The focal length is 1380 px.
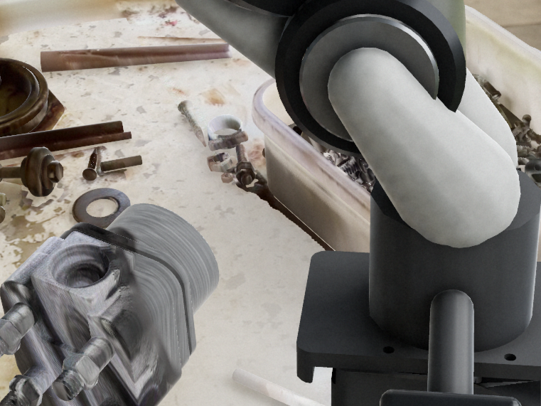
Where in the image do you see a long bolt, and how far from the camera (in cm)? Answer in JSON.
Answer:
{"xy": [40, 170], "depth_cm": 68.8}

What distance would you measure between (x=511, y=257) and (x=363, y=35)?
92 millimetres

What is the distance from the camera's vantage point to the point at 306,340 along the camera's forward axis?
46.5 cm

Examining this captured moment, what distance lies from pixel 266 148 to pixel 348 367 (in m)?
0.23

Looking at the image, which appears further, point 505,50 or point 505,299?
point 505,50

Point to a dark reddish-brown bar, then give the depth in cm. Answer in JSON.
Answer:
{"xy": [67, 139], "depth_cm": 72.5}

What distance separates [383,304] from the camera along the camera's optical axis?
0.46 meters

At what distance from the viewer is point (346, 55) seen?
40.5cm

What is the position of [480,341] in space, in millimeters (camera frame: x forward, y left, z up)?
(456, -70, -46)

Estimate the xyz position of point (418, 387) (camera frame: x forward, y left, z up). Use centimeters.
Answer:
(46.2, -5.0, -6.2)

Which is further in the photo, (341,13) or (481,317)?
(481,317)

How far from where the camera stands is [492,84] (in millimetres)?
717

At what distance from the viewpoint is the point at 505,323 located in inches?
17.97

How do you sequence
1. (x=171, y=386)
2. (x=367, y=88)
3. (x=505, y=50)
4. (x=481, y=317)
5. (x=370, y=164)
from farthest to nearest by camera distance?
(x=505, y=50)
(x=171, y=386)
(x=481, y=317)
(x=370, y=164)
(x=367, y=88)

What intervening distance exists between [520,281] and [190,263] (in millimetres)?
159

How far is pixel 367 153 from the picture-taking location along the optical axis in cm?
41.6

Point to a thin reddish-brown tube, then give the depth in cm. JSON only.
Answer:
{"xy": [70, 60], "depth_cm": 77.6}

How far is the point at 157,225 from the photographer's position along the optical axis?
0.56m

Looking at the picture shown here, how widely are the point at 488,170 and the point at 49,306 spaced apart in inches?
7.65

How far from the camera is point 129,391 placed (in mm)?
537
